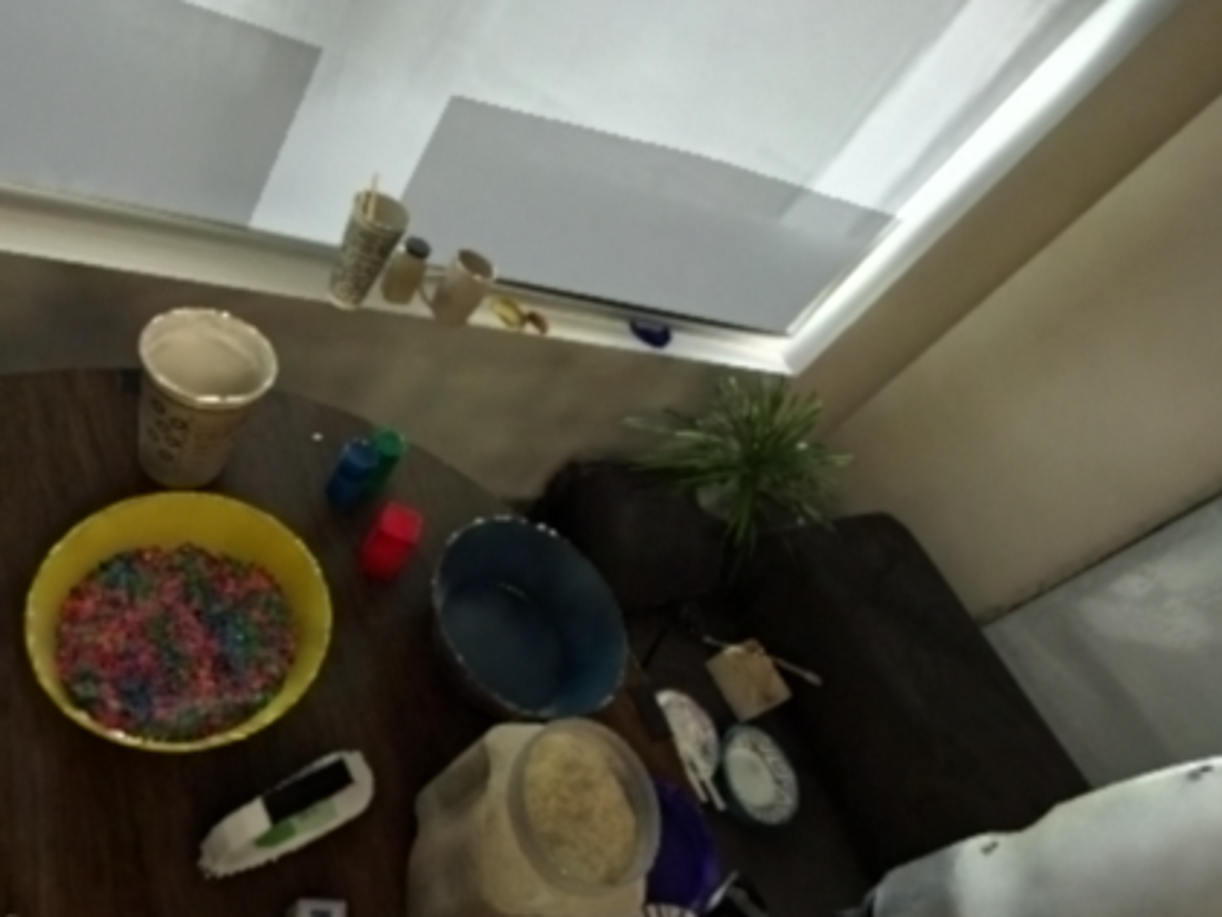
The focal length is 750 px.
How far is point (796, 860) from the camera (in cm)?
143.8
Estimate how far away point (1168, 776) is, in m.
0.28
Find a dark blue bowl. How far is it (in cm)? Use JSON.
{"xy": [509, 607], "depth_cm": 66.4}
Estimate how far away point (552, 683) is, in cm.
63.3
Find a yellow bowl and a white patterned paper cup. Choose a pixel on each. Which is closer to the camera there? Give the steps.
Yellow bowl: at (126, 526), depth ≈ 50.3 cm
White patterned paper cup: at (222, 358), depth ≈ 59.2 cm
Compare the depths: 50.3 < 59.2
Closer to the camera: yellow bowl
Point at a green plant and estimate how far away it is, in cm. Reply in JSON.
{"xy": [756, 454], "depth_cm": 156.9}
